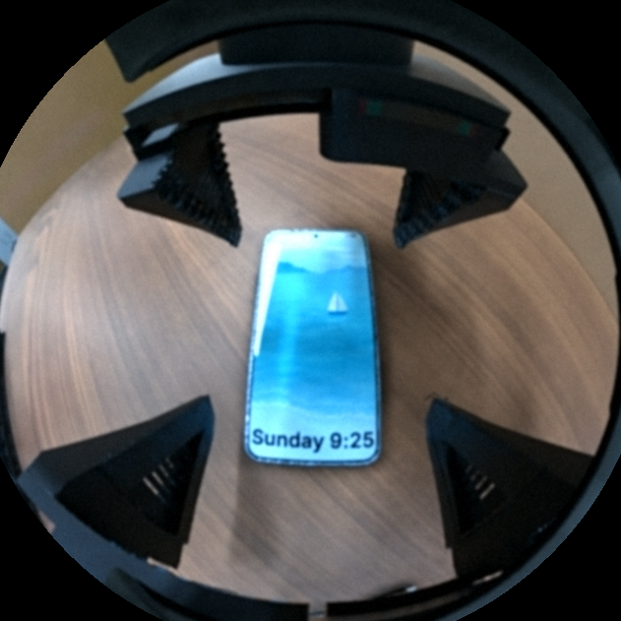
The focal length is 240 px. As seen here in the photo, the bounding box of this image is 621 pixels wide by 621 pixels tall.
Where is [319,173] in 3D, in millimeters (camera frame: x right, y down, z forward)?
(9, -132, 202)

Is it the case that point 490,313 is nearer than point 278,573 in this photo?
No

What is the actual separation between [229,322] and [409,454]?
13.5 centimetres

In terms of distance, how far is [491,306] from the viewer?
143 mm

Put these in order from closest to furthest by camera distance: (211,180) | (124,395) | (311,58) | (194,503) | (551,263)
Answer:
(311,58)
(194,503)
(211,180)
(124,395)
(551,263)

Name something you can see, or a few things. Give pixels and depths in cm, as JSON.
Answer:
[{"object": "phone", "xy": [291, 349], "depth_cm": 12.7}]

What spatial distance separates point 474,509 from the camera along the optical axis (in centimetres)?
4.6

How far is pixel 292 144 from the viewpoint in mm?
230

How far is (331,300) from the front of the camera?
137 millimetres

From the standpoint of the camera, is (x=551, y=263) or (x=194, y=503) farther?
(x=551, y=263)

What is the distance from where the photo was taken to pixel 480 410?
0.115m

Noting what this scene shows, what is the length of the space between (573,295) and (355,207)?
0.272m

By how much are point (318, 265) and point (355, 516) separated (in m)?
0.155

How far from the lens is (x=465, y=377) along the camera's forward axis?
124 mm

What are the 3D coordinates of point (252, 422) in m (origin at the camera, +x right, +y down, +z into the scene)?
(-0.031, 0.059, 0.112)

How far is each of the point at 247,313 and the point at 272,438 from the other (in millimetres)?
77

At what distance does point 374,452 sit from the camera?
0.103m

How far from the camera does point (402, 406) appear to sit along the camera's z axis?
120mm
